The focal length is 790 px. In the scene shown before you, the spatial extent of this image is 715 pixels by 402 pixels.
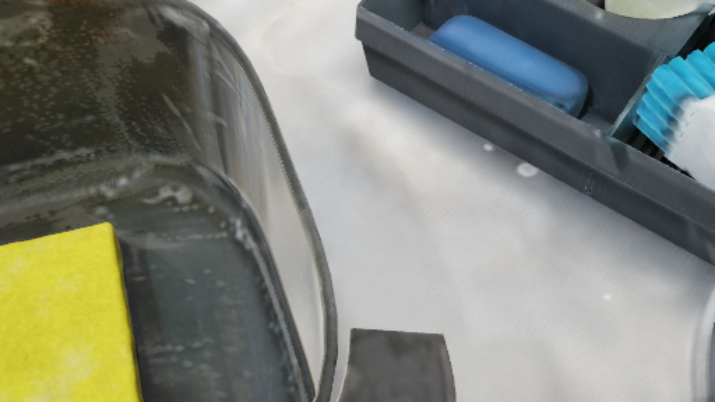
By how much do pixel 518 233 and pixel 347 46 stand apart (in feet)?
0.514

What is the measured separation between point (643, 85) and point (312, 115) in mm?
172

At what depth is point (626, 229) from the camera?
394 millimetres

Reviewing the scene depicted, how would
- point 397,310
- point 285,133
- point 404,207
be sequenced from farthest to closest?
point 285,133
point 404,207
point 397,310

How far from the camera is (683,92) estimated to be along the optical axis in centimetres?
34.0

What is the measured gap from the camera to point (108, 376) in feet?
1.032

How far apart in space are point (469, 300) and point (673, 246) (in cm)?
10.7

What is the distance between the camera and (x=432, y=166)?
1.367 ft

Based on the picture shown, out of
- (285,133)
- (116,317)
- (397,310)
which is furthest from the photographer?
(285,133)

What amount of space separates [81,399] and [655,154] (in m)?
0.274

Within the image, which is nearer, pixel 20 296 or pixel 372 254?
pixel 20 296

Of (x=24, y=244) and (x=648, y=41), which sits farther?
(x=648, y=41)

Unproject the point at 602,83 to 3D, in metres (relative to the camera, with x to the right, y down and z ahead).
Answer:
(0.127, -0.061, 0.412)

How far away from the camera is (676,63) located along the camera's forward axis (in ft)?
1.143

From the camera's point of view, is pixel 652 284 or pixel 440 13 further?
pixel 440 13

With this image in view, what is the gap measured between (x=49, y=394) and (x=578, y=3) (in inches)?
11.80

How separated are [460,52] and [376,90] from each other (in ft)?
0.184

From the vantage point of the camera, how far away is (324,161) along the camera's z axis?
418mm

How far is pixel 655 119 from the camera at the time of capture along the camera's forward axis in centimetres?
36.3

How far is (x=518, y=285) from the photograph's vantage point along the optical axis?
1.233ft

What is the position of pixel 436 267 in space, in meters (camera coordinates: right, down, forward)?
(0.038, 0.032, 0.381)

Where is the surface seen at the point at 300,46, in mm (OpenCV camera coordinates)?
(-33, -91, 468)

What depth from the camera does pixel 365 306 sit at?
1.211 ft
